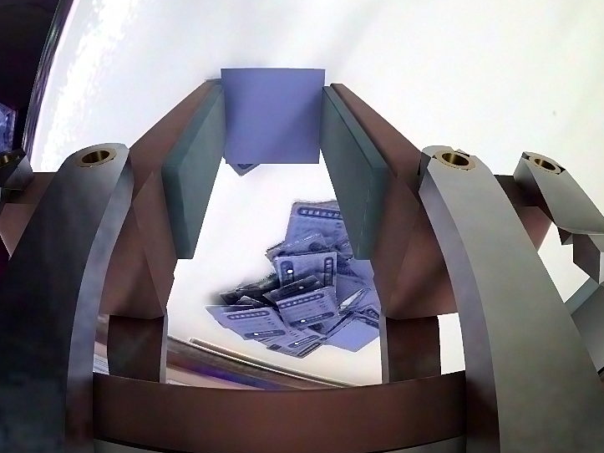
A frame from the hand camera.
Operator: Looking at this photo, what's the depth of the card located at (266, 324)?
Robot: 19 centimetres
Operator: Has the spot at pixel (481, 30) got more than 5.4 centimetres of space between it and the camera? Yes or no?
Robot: Yes
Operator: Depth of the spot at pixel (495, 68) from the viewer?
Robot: 13 centimetres
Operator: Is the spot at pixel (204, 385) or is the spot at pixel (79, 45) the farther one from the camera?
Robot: The spot at pixel (204, 385)
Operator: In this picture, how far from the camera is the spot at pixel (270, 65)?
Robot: 13 centimetres
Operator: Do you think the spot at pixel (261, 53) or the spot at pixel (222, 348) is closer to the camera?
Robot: The spot at pixel (261, 53)
